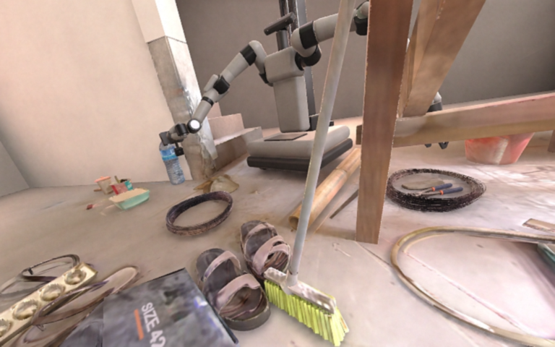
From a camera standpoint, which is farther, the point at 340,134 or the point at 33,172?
the point at 33,172

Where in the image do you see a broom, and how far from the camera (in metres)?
(324, 315), 0.311 metres

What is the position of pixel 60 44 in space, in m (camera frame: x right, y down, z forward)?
(-1.364, -0.811, 1.225)

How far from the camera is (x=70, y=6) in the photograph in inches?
43.69

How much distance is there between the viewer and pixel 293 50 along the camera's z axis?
0.926 meters

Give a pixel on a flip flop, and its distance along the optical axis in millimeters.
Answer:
[45, 330], 413 millimeters

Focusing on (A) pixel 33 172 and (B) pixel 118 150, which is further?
(A) pixel 33 172

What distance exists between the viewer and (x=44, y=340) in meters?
0.393

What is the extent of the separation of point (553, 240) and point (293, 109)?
3.106ft

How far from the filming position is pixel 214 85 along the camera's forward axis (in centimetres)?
103.9

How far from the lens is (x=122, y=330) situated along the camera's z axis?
262 millimetres

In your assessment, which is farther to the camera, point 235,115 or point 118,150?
point 235,115

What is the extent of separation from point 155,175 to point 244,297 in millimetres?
1303

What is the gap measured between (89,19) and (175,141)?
2.882ft

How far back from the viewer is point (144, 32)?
40.33 inches

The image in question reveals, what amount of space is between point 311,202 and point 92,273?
2.125 feet

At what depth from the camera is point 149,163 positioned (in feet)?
4.509

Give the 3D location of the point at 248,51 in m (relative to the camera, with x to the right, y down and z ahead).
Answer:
(-0.153, -0.637, 1.020)

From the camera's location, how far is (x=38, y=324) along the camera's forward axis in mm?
399

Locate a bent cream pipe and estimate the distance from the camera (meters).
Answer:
[439, 306], 0.334 meters
